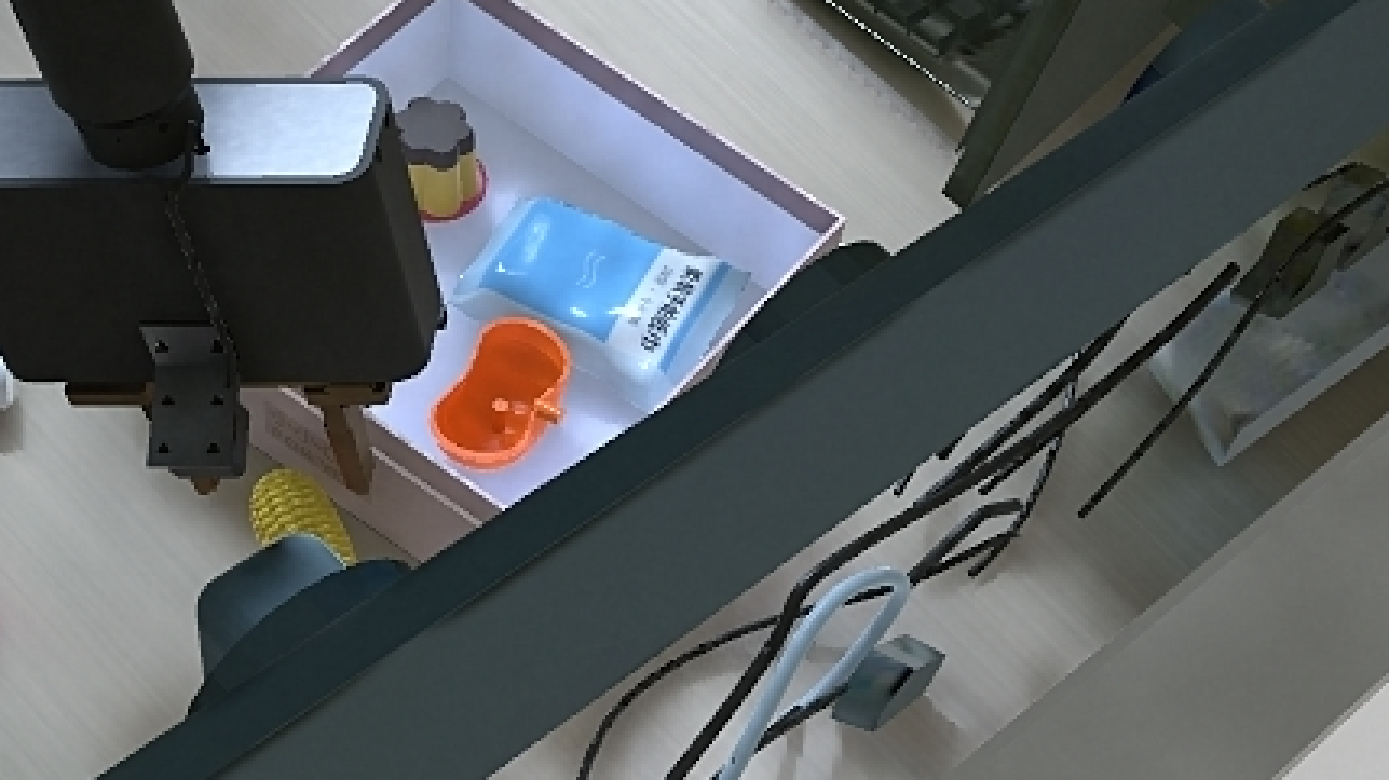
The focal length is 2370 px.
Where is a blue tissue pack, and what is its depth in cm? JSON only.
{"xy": [581, 276], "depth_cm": 94.2}
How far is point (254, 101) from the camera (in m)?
0.72
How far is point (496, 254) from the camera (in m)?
0.94
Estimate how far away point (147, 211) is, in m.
0.71
